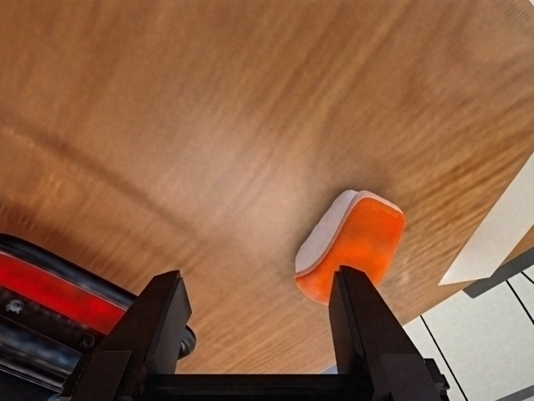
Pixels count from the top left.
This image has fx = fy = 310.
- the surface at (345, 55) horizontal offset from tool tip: 3.3 centimetres right
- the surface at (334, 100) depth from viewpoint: 12.8 centimetres
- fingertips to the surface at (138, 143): 8.0 centimetres
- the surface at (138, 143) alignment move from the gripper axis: 5.3 centimetres left, 3.9 centimetres up
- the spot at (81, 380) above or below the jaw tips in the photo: below
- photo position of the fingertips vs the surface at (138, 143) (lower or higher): lower
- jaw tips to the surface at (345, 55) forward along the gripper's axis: 4.6 centimetres
